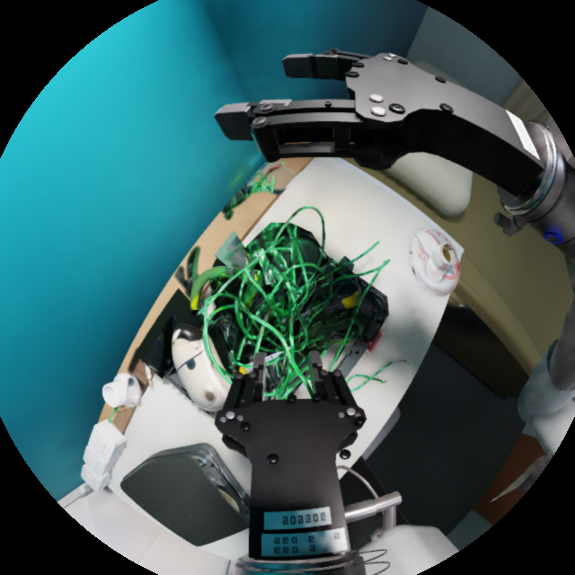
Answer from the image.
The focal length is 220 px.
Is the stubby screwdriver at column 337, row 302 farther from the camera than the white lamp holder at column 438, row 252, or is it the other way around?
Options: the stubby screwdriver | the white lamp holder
the white lamp holder
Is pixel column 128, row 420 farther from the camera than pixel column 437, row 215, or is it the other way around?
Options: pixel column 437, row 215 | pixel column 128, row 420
pixel column 437, row 215
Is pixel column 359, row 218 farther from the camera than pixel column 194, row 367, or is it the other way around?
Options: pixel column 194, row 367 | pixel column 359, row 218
pixel column 359, row 218
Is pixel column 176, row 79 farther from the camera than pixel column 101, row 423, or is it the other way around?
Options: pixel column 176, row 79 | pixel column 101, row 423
pixel column 101, row 423
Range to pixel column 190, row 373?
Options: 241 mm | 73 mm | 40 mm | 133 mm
241 mm
